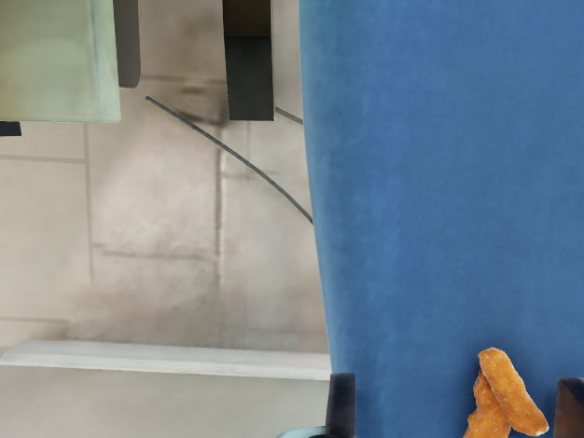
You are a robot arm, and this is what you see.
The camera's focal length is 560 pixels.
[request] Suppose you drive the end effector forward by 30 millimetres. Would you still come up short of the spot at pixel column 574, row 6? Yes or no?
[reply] No
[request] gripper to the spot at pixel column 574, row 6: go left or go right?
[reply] Right
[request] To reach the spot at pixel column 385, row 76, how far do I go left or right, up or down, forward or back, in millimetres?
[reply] 20 millimetres left, 94 millimetres up and 13 millimetres forward
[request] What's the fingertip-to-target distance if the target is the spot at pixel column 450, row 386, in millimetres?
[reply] 14 millimetres
